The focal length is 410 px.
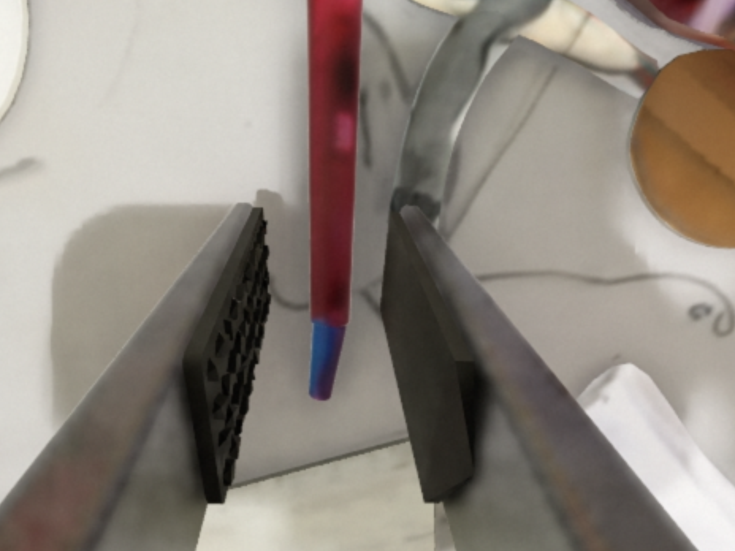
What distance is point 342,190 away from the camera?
3.70 inches

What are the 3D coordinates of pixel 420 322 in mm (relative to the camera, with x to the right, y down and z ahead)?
(7, 7, 59)

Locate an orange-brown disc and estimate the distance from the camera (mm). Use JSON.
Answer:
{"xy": [718, 155], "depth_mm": 117}

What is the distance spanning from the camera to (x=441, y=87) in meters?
0.103

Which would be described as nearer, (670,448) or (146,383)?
(146,383)

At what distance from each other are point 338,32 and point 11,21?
0.274 ft

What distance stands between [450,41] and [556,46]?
28mm

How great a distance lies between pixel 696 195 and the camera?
117mm

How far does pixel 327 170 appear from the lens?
0.304 ft

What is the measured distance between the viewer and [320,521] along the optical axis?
0.343 feet

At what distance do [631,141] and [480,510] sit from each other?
0.108 m

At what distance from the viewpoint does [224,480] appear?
2.01 inches

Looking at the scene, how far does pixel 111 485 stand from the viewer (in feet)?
0.089

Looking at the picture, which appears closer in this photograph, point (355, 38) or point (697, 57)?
point (355, 38)

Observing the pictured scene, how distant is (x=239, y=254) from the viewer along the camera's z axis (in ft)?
0.205

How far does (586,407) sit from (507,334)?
0.267 ft

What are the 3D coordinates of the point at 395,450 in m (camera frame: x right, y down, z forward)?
(0.006, 0.045, 0.107)

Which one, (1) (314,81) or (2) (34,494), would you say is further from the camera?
(1) (314,81)
